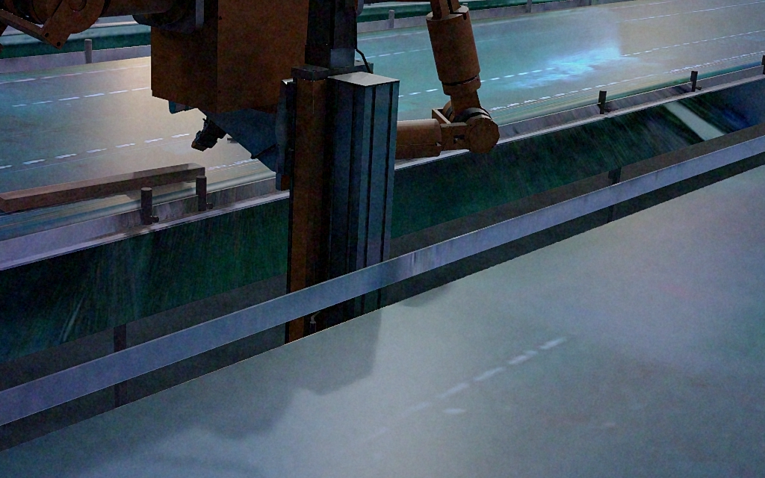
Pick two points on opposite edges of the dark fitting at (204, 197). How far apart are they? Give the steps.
Physical span ≈ 6.8 cm
Endpoints: (201, 175), (206, 210)
Span in the image = √((206 − 201)² + (210 − 175)²) = 35 px
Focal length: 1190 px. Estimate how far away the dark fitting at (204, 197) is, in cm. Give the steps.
Distance = focal length × physical span ÷ span in the image = 1190 × 6.8 ÷ 35 = 231.2 cm
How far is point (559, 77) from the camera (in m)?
3.662
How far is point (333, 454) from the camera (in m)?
1.343
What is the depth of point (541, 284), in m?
1.906
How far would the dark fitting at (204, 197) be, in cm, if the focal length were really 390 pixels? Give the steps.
Distance = focal length × physical span ÷ span in the image = 390 × 6.8 ÷ 35 = 75.8 cm
